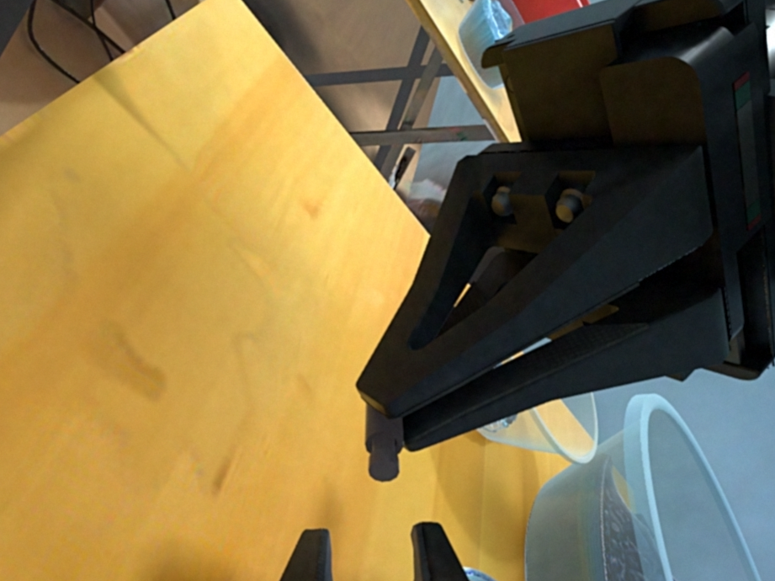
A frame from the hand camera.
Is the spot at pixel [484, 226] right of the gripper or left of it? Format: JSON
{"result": "right"}
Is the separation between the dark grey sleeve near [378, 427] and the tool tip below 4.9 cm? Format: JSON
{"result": true}
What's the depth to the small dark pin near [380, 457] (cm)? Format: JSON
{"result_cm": 11.0}
